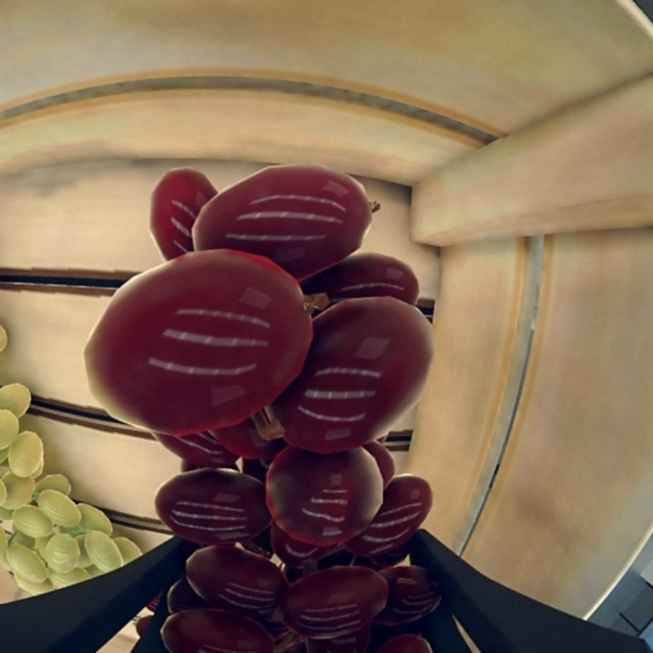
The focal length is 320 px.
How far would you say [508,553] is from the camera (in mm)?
78

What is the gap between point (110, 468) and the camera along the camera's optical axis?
0.461 feet

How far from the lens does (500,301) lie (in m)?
0.11

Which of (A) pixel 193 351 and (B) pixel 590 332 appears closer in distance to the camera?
(A) pixel 193 351

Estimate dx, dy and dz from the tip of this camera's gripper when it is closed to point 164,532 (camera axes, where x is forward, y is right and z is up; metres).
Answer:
(0.069, -0.094, -0.059)

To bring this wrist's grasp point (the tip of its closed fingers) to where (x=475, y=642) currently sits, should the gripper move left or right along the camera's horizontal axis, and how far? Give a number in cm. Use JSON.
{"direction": "right", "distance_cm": 3.6}

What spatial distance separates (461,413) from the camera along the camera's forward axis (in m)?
0.12

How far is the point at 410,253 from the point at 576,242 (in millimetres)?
86

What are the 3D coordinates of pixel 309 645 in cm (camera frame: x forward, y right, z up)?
(5.4, -0.5, -8.4)

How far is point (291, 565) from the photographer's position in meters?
0.06

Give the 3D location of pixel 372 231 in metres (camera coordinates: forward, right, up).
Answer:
(0.145, 0.022, 0.045)

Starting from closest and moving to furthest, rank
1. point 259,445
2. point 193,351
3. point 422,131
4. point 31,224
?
point 193,351 < point 259,445 < point 422,131 < point 31,224

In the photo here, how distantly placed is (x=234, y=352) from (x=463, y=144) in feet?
0.35

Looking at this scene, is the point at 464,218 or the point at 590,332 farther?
the point at 464,218

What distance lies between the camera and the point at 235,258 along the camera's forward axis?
1.03 inches

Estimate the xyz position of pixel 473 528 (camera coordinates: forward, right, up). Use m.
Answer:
(0.204, 0.120, -0.165)

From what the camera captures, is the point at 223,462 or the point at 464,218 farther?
the point at 464,218

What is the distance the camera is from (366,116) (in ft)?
0.27

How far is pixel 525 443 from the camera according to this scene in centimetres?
8.5

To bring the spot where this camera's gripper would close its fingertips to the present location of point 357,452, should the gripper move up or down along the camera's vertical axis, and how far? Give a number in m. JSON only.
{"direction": "up", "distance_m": 0.053}

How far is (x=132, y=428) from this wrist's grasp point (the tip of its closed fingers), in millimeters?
113

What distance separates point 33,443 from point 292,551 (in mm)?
146

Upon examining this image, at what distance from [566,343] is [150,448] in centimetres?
18.7

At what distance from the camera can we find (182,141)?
10.5 cm

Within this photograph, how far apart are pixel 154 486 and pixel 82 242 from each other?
0.14 m

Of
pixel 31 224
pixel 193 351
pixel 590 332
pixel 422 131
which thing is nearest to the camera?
pixel 193 351
